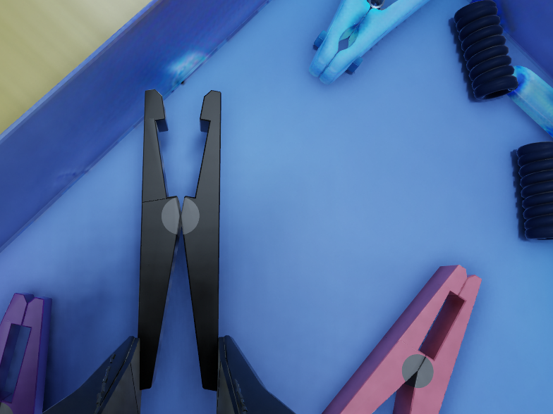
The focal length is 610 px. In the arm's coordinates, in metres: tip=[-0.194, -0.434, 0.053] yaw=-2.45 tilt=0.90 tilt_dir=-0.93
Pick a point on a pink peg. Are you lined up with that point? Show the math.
Pink peg: at (419, 370)
Spot straight below the gripper: (175, 322)
Error right in the picture ≈ 0.066 m
Error up in the picture ≈ -0.012 m
Picture right, in the arm's axes = (cos(yaw), sin(yaw)) = (cos(-2.45), sin(-2.45)) = (-0.770, -0.638)
Picture up, in the arm's axes = (-sin(yaw), cos(yaw)) = (0.638, -0.770)
Move = error right × picture right + error up × picture up = 0.066 × (-0.770, -0.638) + (-0.012) × (0.638, -0.770) = (-0.058, -0.033) m
Target = tip + move = (-0.194, -0.434) + (-0.058, -0.033) = (-0.252, -0.467) m
Distance to move = √((-0.058)² + (-0.033)²) = 0.067 m
Lined up (within 0.02 m)? 0.067 ≥ 0.02, so no
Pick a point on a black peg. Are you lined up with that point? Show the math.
Black peg: at (159, 280)
Spot straight below the gripper: (175, 322)
Error right in the picture ≈ -0.005 m
Error up in the picture ≈ 0.012 m
Picture right, in the arm's axes = (cos(yaw), sin(yaw)) = (cos(-2.45), sin(-2.45)) = (-0.770, -0.638)
Picture up, in the arm's axes = (-sin(yaw), cos(yaw)) = (0.638, -0.770)
Move = error right × picture right + error up × picture up = -0.005 × (-0.770, -0.638) + 0.012 × (0.638, -0.770) = (0.012, -0.006) m
Target = tip + move = (-0.194, -0.434) + (0.012, -0.006) = (-0.182, -0.440) m
Distance to move = √(0.012² + (-0.006)²) = 0.013 m
Lined up (within 0.02 m)? 0.013 < 0.02, so yes
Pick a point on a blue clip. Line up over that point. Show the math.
Blue clip: at (338, 29)
Spot straight below the gripper: (175, 322)
Error right in the picture ≈ 0.046 m
Error up in the picture ≈ 0.087 m
Picture right, in the arm's axes = (cos(yaw), sin(yaw)) = (cos(-2.45), sin(-2.45)) = (-0.770, -0.638)
Picture up, in the arm's axes = (-sin(yaw), cos(yaw)) = (0.638, -0.770)
Move = error right × picture right + error up × picture up = 0.046 × (-0.770, -0.638) + 0.087 × (0.638, -0.770) = (0.020, -0.096) m
Target = tip + move = (-0.194, -0.434) + (0.020, -0.096) = (-0.174, -0.530) m
Distance to move = √(0.020² + (-0.096)²) = 0.098 m
Lined up already (within 0.02 m)? 0.098 ≥ 0.02, so no
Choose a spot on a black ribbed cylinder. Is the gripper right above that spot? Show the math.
Black ribbed cylinder: at (477, 37)
Spot straight below the gripper: (175, 322)
Error right in the picture ≈ 0.090 m
Error up in the picture ≈ 0.087 m
Picture right, in the arm's axes = (cos(yaw), sin(yaw)) = (cos(-2.45), sin(-2.45)) = (-0.770, -0.638)
Picture up, in the arm's axes = (-sin(yaw), cos(yaw)) = (0.638, -0.770)
Move = error right × picture right + error up × picture up = 0.090 × (-0.770, -0.638) + 0.087 × (0.638, -0.770) = (-0.014, -0.124) m
Target = tip + move = (-0.194, -0.434) + (-0.014, -0.124) = (-0.208, -0.558) m
Distance to move = √((-0.014)² + (-0.124)²) = 0.125 m
Lined up (within 0.02 m)? 0.125 ≥ 0.02, so no
